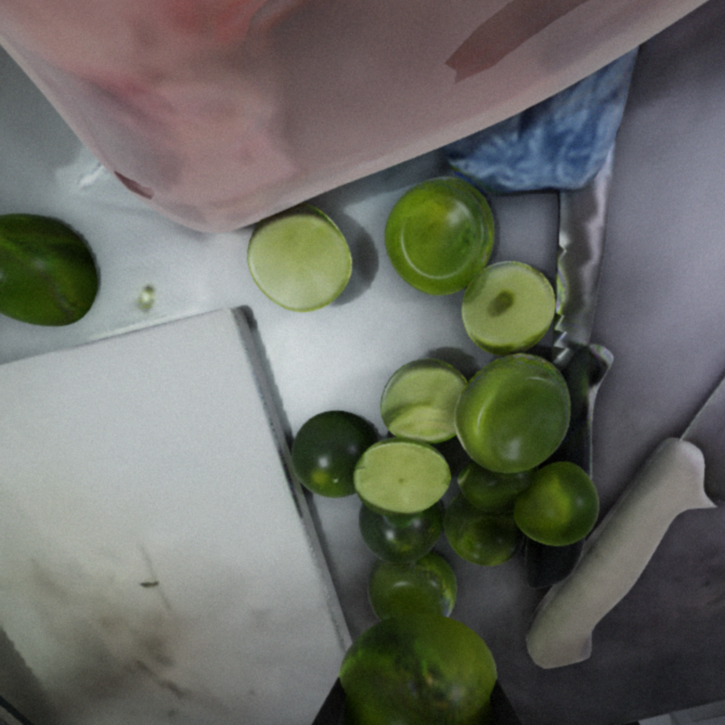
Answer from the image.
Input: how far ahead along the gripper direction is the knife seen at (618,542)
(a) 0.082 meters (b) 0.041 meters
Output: (a) 0.082 meters
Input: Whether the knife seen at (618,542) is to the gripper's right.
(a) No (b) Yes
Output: (b) Yes
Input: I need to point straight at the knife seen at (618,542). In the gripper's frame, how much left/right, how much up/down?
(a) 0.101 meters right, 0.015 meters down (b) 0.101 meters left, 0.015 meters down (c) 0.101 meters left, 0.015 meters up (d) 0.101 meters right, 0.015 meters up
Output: (a) 0.101 meters right, 0.015 meters down
